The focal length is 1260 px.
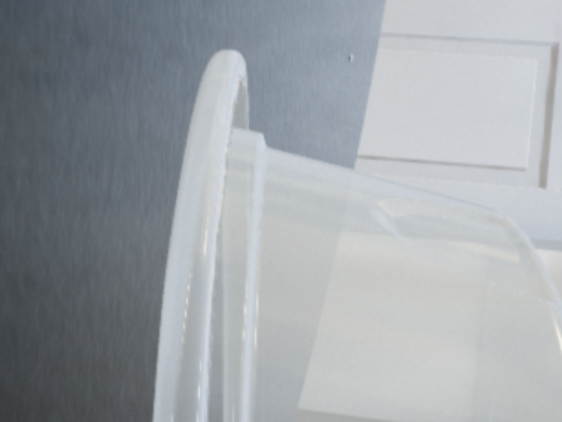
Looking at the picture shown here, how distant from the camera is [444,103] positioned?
195.6cm

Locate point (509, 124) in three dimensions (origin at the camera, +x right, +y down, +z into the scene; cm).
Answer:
(34.7, -13.2, 192.6)

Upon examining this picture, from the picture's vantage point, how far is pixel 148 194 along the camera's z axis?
0.235 metres

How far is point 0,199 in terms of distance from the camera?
0.561 feet

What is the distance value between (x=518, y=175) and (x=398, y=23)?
1.055 ft

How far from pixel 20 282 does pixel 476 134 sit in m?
1.783

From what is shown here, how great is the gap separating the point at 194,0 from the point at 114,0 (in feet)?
0.157

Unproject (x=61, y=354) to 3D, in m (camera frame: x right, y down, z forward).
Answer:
(-0.035, 0.023, 0.199)

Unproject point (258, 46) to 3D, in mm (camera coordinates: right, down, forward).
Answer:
(-6, -41, 312)

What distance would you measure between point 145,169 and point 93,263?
0.095 feet

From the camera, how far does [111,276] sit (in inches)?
8.61

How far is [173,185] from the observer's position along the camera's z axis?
0.251m

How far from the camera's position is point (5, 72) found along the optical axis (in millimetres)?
169

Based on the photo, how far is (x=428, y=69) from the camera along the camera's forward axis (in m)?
1.984

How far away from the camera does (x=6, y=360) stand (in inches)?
7.00

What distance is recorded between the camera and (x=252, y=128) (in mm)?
314
